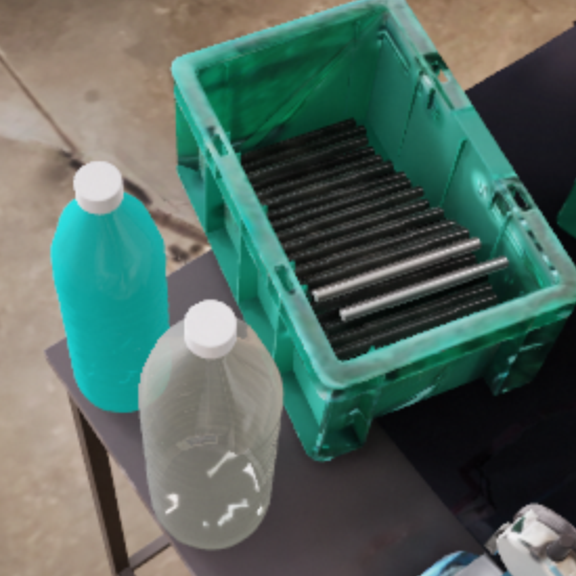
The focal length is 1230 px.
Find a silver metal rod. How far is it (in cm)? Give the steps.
Pixel: (338, 288)
Edge pixels: (314, 297), (479, 241)
Span in pixels = sqrt((479 - 314)^2 + (297 - 241)^2) = 174 px
Physical span: about 13.6 cm
Distance from the camera = focal length * physical span / span in pixels = 1230 * 13.6 / 174 = 96.1 cm
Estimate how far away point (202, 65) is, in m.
0.995
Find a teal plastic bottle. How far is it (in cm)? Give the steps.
Pixel: (118, 269)
Edge pixels: (60, 311), (167, 297)
Span in pixels = sqrt((167 - 60)^2 + (311 - 297)^2) = 108 px
Physical span: about 7.7 cm
Distance from the camera = focal length * physical span / span in pixels = 1230 * 7.7 / 108 = 87.7 cm
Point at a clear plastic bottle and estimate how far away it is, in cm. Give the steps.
Pixel: (183, 428)
Edge pixels: (142, 434), (278, 434)
Span in pixels = 278 - 142 = 136 px
Physical span: about 8.7 cm
Distance from the camera = focal length * physical span / span in pixels = 1230 * 8.7 / 136 = 78.7 cm
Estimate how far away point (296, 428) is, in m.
0.985
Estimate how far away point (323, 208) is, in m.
1.017
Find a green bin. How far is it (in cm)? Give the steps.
Pixel: (442, 141)
Edge pixels: (286, 23), (454, 387)
Span in pixels = sqrt((454 - 286)^2 + (387 - 23)^2) = 401 px
Physical span: about 32.3 cm
Distance from the camera = focal length * physical span / span in pixels = 1230 * 32.3 / 401 = 99.1 cm
